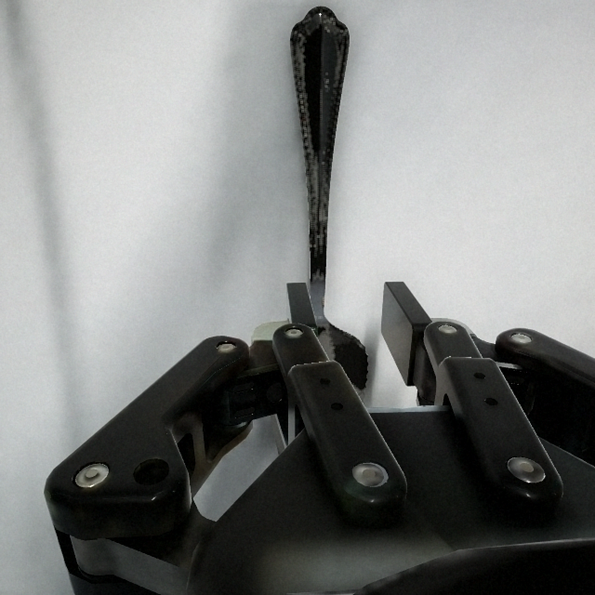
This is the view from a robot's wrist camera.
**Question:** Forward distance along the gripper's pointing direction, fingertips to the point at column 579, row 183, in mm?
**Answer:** About 31 mm.

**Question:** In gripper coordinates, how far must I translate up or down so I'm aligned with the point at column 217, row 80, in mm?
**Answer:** 77 mm up.

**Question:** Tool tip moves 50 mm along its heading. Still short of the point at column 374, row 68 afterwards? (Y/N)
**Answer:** N.

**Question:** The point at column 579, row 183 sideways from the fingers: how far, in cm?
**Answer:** 10.1 cm right.

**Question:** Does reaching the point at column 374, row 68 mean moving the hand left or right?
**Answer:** Right.

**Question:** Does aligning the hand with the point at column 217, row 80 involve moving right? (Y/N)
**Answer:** N.

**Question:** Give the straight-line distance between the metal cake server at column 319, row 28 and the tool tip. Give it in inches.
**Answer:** About 3.8 in.

